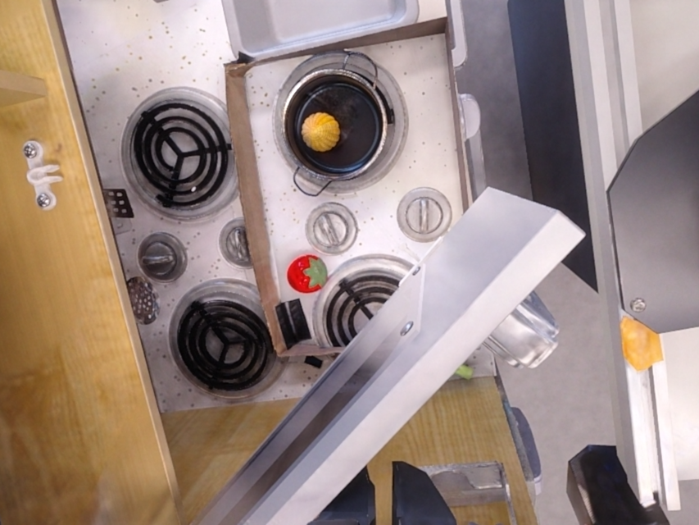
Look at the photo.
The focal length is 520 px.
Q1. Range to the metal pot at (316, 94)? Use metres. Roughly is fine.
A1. about 0.50 m

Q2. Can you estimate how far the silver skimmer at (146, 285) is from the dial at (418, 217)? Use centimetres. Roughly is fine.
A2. about 27 cm

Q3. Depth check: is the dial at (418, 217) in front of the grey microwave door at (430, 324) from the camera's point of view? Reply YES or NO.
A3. NO

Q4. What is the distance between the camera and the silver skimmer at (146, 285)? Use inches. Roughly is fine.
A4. about 20 in

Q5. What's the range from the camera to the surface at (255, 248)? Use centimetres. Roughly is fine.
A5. about 52 cm

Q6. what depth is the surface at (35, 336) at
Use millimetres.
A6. about 339 mm

